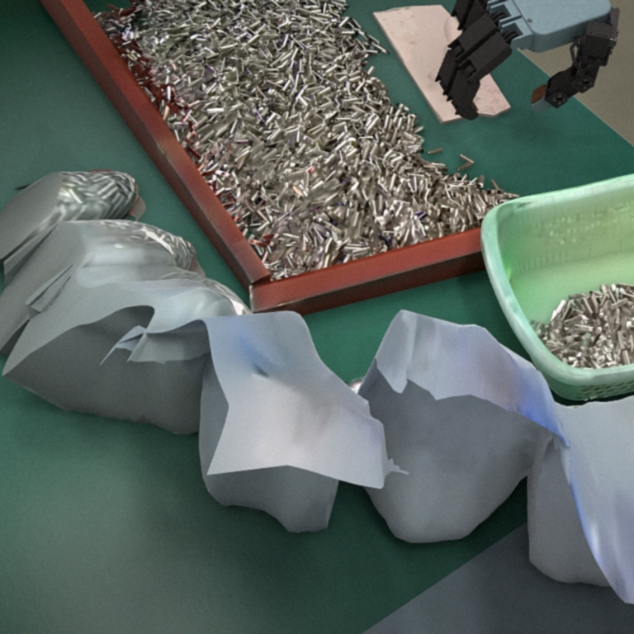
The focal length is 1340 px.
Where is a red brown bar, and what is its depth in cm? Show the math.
Location: (290, 294)
Edges: (362, 257), (373, 297)
Size in the image = √((373 - 362)² + (297 - 257)²) = 41 px
Physical size ≈ 4.0 cm
Depth = focal length · physical size / size in the image = 1340 · 4.0 / 41 = 130.7 cm
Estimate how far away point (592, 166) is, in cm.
144.1
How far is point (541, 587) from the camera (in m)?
1.115
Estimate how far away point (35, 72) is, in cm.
146.4
